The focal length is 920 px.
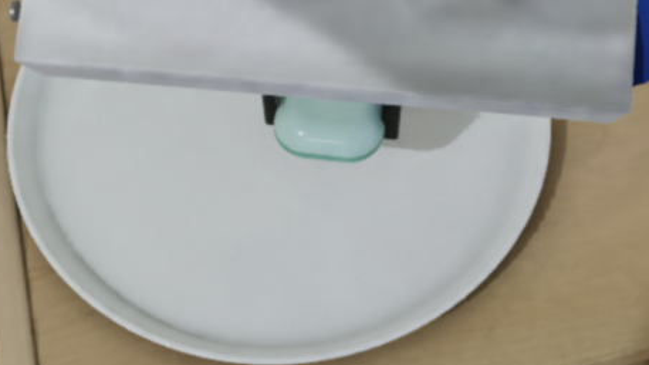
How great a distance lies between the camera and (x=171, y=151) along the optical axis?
0.453 meters

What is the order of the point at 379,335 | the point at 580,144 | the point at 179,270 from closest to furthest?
the point at 379,335, the point at 179,270, the point at 580,144

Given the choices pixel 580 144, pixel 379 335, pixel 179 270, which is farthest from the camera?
pixel 580 144

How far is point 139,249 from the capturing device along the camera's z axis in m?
0.428

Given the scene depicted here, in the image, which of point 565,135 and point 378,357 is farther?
point 565,135

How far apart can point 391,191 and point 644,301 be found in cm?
12.5

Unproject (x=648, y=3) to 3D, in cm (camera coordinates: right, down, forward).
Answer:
(6.8, -3.8, 19.8)

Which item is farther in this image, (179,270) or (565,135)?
(565,135)

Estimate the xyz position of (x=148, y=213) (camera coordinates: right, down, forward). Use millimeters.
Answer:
(-84, 15, 437)

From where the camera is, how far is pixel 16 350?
16.06 inches

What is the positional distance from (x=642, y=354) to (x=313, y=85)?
10.98 inches

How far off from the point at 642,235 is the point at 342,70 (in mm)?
285

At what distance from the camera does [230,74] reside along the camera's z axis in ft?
0.650

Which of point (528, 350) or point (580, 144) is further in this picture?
point (580, 144)

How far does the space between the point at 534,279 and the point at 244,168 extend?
14.6 centimetres

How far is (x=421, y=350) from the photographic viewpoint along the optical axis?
16.16 inches

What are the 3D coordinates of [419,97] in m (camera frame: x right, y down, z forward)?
(0.020, -0.018, 0.199)

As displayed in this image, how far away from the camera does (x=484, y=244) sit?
42.6 cm

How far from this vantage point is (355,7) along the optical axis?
0.651ft

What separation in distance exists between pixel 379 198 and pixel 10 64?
210 mm

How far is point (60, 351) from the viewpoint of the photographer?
41.1 centimetres

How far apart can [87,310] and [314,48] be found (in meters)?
0.262

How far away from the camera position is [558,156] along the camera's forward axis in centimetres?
45.8
